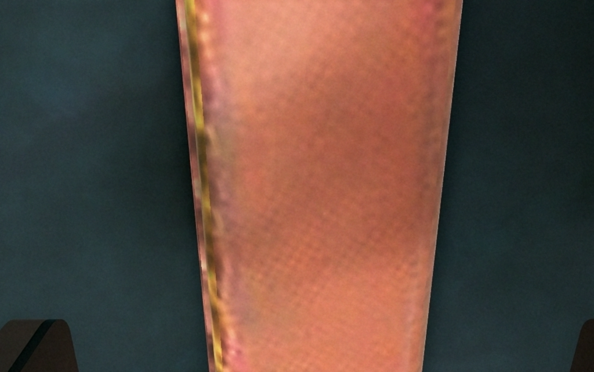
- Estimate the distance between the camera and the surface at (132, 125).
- 4.4 inches
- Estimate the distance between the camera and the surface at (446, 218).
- 4.8 inches
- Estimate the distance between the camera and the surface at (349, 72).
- 3.3 inches
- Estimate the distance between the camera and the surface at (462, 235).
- 4.9 inches
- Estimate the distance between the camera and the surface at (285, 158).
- 3.5 inches
